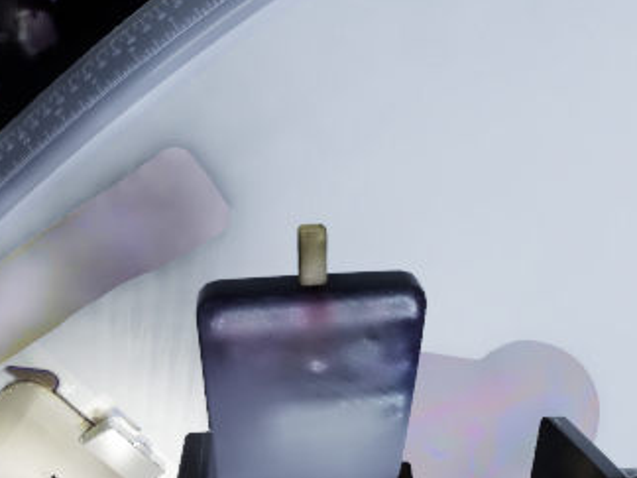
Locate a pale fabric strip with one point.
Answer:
[12,288]

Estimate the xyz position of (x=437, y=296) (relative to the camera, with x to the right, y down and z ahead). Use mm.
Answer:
(73, 33, 384)

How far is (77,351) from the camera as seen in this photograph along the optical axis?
0.372 metres

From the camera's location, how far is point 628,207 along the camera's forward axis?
0.370m

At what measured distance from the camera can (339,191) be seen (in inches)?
13.63

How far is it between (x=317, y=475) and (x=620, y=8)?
29.2cm

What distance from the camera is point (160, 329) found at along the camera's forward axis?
0.372 m

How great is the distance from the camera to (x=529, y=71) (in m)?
0.327

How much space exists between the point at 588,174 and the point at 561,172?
0.019 metres

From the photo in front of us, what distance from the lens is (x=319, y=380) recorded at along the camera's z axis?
222 millimetres

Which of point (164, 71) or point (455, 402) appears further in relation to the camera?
point (455, 402)

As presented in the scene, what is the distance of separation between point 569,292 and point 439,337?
92 mm

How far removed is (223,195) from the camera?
0.339 meters

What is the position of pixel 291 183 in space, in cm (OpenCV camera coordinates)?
(-1.4, -3.0, 34.1)

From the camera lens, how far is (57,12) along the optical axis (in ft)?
3.090

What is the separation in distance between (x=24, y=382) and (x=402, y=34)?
1.034 ft
